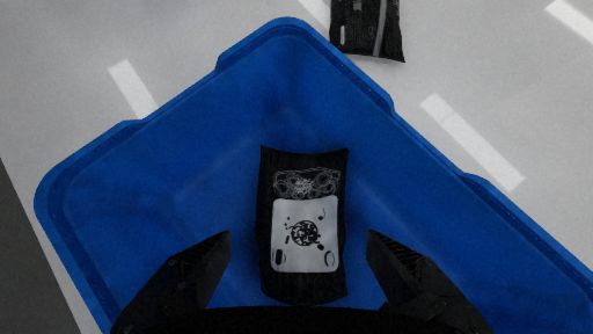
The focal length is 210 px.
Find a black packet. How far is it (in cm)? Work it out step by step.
Location: (306, 218)
Endpoints: (254, 225), (346, 225)
Size in the image = 346 - 254 = 92 px
Real size ≈ 8.1 cm
Distance from the camera = focal length × real size / size in the image = 210 × 8.1 / 92 = 18.5 cm
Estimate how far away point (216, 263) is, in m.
0.128
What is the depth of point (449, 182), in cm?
15.8
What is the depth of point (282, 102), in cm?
23.3
